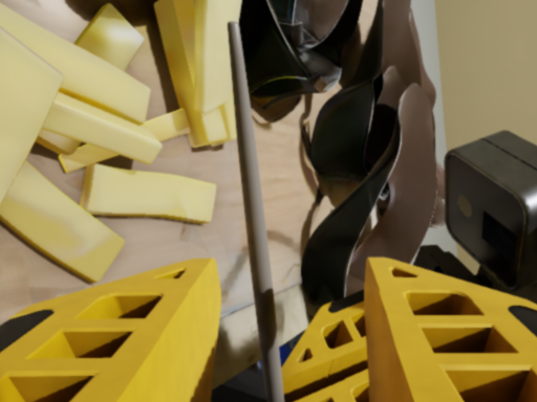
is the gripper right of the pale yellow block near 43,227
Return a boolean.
true
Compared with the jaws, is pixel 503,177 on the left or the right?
right
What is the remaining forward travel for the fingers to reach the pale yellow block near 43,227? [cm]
10.1 centimeters
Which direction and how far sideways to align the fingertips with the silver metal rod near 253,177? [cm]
left: 0.8 centimeters
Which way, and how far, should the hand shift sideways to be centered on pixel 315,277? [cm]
right: 0.7 centimeters
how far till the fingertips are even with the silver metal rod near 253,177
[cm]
0.7 centimeters
